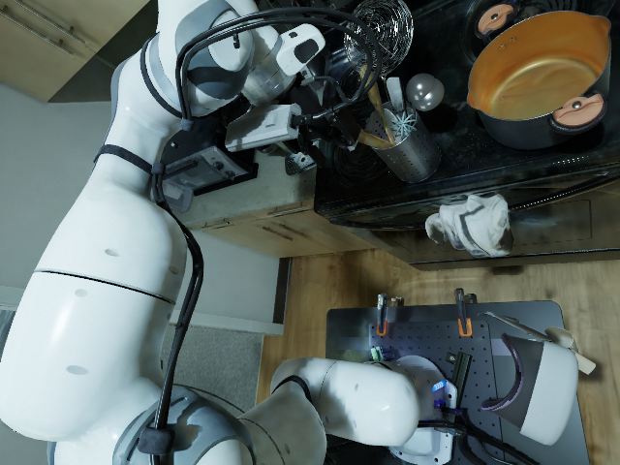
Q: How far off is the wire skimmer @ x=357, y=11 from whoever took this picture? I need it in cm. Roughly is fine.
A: 72 cm
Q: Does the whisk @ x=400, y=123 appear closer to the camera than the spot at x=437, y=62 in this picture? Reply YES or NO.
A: YES
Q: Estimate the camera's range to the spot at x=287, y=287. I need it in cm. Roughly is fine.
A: 227 cm
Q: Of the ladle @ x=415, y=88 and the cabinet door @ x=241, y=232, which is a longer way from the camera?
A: the cabinet door
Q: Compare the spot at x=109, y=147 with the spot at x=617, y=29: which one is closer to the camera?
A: the spot at x=109, y=147
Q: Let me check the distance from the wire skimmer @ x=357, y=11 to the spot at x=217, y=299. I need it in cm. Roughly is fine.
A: 149 cm
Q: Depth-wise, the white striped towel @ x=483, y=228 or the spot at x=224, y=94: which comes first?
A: the spot at x=224, y=94
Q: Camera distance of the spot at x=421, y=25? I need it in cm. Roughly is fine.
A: 102 cm
